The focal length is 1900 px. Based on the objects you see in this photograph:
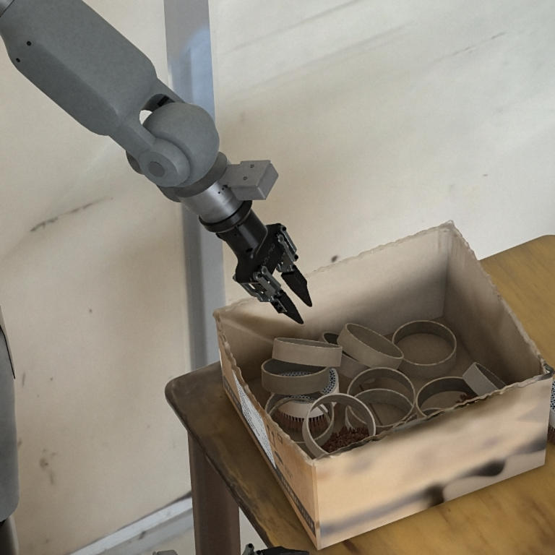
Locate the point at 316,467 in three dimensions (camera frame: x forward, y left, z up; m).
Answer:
(2.264, -0.046, -0.227)

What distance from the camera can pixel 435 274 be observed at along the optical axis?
261.4 centimetres

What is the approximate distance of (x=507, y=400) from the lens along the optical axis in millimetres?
2348

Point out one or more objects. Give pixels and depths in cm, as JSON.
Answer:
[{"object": "ring", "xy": [307, 349], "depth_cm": 245.0}]

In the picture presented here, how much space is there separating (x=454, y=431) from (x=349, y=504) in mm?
157

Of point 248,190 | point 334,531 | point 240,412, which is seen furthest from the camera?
point 240,412

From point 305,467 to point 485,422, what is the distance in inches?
9.58

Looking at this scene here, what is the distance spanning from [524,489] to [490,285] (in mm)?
266

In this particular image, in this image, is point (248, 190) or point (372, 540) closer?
point (248, 190)

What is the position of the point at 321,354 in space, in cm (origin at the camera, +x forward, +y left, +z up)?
(245.4, -5.7, -9.9)

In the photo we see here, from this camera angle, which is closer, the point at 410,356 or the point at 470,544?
the point at 470,544

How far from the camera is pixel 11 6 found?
2.147 meters

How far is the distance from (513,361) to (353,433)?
0.749ft

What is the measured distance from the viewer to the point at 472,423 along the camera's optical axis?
234.7 cm

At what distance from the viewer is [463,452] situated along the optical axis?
2379 mm

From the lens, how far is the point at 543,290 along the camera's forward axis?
272.3 cm

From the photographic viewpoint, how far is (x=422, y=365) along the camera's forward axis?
2.572 metres

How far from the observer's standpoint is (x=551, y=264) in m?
2.763
